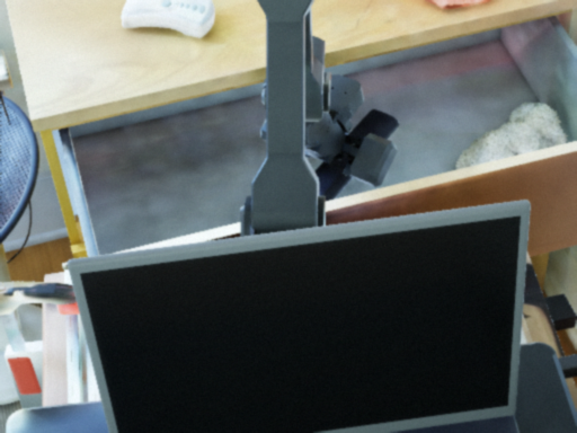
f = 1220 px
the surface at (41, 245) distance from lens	8.1 ft.
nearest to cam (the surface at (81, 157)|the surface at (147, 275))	The surface at (147, 275).
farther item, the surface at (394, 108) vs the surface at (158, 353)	The surface at (394, 108).
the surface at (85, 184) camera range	6.0 ft.
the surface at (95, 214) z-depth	5.9 ft.
